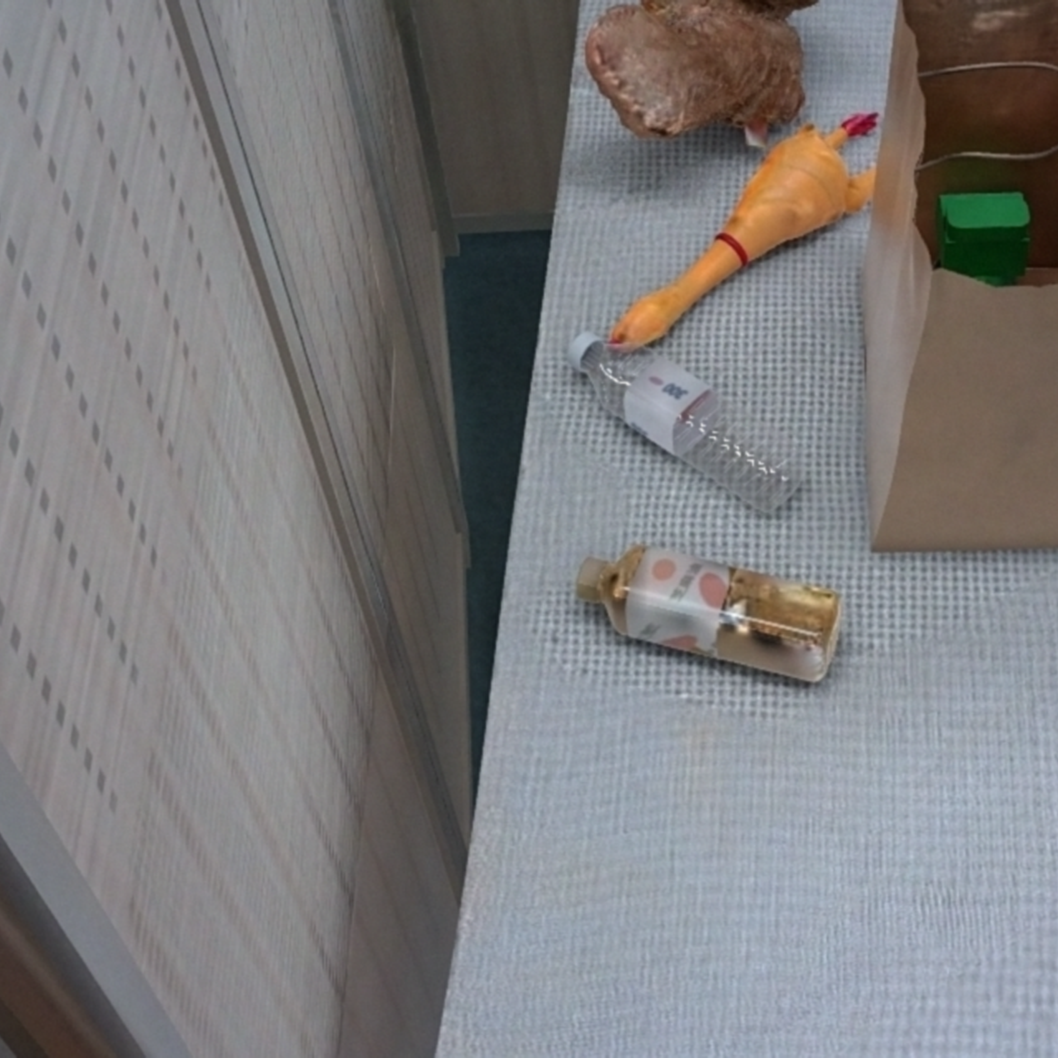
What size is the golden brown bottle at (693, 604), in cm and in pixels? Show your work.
Physical span ≈ 17.1 cm
Edges: (598, 581), (836, 639)
Apparent span = sqrt((836 - 598)^2 + (639 - 581)^2) = 245 px
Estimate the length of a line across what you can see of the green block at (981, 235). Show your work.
Physical span ≈ 7.1 cm
Edges: (937, 235), (1029, 235)
Apparent span = 1029 - 937 = 92 px
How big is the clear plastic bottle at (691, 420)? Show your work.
Physical span ≈ 19.8 cm
Edges: (585, 350), (796, 489)
Apparent span = sqrt((796 - 585)^2 + (489 - 350)^2) = 253 px
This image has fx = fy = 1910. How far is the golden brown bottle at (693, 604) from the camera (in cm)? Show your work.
Depth = focal length * physical span / apparent span = 1910 * 17.1 / 245 = 133.3 cm
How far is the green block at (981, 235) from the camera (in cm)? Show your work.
Depth = focal length * physical span / apparent span = 1910 * 7.1 / 92 = 147.4 cm
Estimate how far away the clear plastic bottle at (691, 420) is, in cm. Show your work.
Depth = focal length * physical span / apparent span = 1910 * 19.8 / 253 = 149.5 cm
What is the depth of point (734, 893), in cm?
122.8
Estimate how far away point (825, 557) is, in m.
1.383
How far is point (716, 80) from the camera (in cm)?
151.1
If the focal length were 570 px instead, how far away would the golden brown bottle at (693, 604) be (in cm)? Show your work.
Depth = focal length * physical span / apparent span = 570 * 17.1 / 245 = 39.8 cm
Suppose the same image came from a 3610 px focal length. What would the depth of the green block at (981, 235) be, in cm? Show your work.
Depth = focal length * physical span / apparent span = 3610 * 7.1 / 92 = 278.6 cm
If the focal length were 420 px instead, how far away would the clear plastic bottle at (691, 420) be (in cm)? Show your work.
Depth = focal length * physical span / apparent span = 420 * 19.8 / 253 = 32.9 cm
